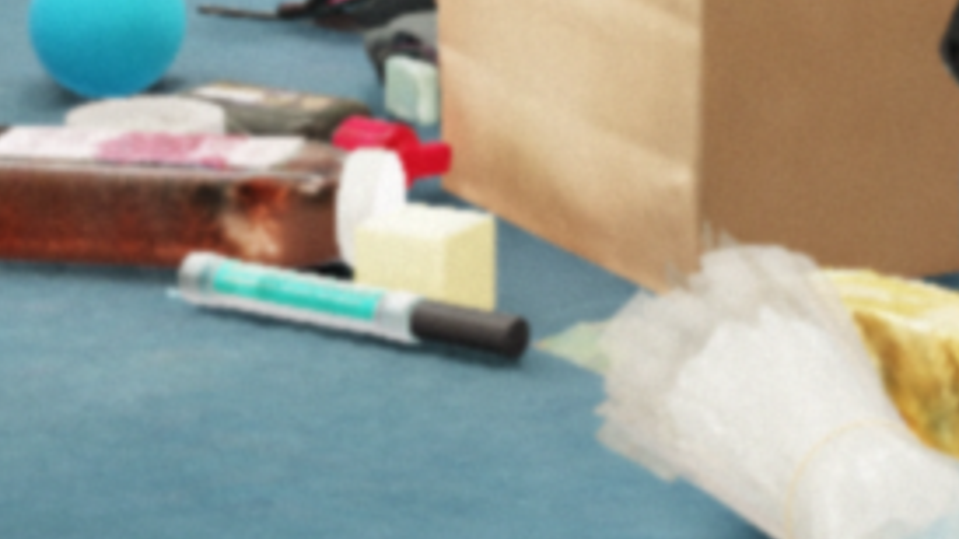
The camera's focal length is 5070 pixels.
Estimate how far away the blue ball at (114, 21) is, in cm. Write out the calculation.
True size: about 6.2 cm
Endpoints: (28, 21), (185, 21)
Apparent size = 185 - 28 = 157 px
Distance = focal length * true size / apparent size = 5070 * 6.2 / 157 = 200.2 cm
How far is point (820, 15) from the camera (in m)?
1.758
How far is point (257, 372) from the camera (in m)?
1.666
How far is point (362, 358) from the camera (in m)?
1.684
